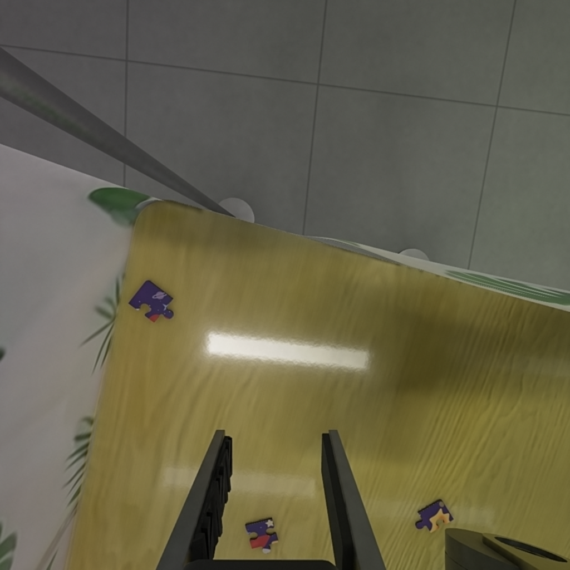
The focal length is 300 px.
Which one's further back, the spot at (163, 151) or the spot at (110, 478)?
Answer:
spot at (163, 151)
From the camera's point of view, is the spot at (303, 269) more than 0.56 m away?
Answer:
No.
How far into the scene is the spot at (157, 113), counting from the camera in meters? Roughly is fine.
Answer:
0.95
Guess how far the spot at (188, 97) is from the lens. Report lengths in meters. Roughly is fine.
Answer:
0.94
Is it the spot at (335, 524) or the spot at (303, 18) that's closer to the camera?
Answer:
spot at (335, 524)
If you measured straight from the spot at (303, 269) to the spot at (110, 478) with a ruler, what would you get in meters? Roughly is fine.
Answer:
0.30
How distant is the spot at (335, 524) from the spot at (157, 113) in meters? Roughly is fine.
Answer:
1.14
